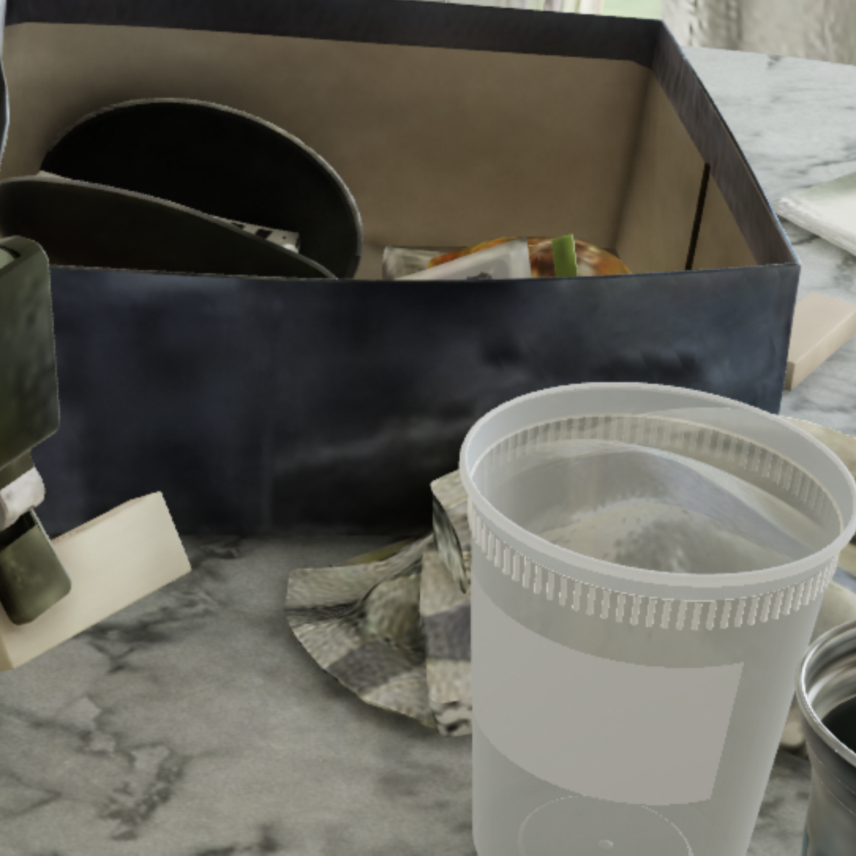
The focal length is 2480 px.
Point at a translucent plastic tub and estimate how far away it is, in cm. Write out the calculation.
Position in the image: (668, 551)
Edge pixels: (470, 619), (816, 619)
Span in the image = 816 - 470 = 346 px
Physical span: about 10.0 cm
Distance from the camera = focal length * physical span / span in the image = 2480 * 10.0 / 346 = 71.7 cm
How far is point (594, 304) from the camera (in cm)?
90.3
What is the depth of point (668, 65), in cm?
113.0
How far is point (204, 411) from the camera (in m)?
0.917
